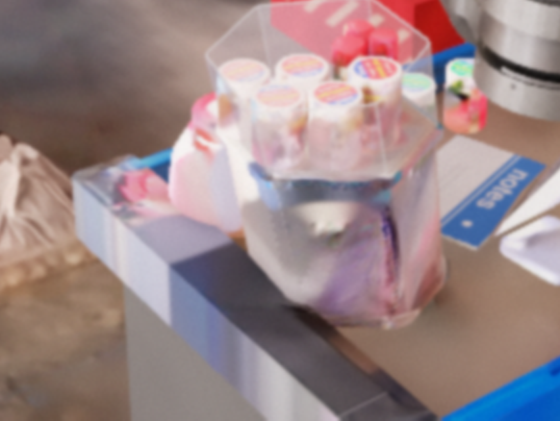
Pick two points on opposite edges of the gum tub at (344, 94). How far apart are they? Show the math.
Actual size ≈ 5.0 cm
Opposite edges: (308, 95), (361, 91)
Size in pixels = √((361 − 308)² + (95 − 91)²) = 53 px
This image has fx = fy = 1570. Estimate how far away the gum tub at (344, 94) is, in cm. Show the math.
Distance from the camera = focal length × actual size ÷ size in pixels = 1570 × 5.0 ÷ 53 = 148.1 cm
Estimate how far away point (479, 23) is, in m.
1.00
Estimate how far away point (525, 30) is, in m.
0.95
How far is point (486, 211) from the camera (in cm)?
173.0
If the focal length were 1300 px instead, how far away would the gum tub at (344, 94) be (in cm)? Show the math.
Distance from the camera = focal length × actual size ÷ size in pixels = 1300 × 5.0 ÷ 53 = 122.6 cm
